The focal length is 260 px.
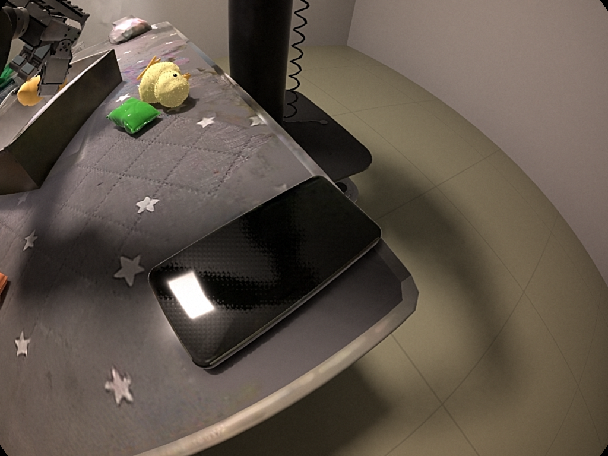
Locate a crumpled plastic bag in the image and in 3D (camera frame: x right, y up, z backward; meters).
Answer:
(118, 35), at (-0.572, 0.594, -0.486)

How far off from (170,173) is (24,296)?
0.19 metres

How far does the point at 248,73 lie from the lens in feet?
1.79

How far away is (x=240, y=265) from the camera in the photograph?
15.9cm

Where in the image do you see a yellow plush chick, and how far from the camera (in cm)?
(171, 94), 25.2 cm

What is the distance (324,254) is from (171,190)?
142 millimetres

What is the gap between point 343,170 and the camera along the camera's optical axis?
2.420 feet

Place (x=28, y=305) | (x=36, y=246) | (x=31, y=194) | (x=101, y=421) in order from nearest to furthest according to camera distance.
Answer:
(x=101, y=421)
(x=28, y=305)
(x=36, y=246)
(x=31, y=194)

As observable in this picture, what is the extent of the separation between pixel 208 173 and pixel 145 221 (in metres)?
0.07

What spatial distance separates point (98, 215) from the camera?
0.18 metres

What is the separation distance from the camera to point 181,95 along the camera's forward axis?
262 mm

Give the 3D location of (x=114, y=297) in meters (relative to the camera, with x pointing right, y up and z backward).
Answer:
(-0.134, -0.049, -0.144)

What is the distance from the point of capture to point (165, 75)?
242 mm

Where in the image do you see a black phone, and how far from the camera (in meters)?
(226, 291), 0.148 meters

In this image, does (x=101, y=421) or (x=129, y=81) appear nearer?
(x=101, y=421)

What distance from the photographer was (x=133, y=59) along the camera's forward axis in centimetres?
40.4

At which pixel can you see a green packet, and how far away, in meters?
[132,113], 0.230 meters

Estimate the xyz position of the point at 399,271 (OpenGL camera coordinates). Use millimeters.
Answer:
(71, -32, -180)

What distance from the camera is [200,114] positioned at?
0.889ft

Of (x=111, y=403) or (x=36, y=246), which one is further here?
(x=36, y=246)

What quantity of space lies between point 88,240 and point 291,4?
617mm
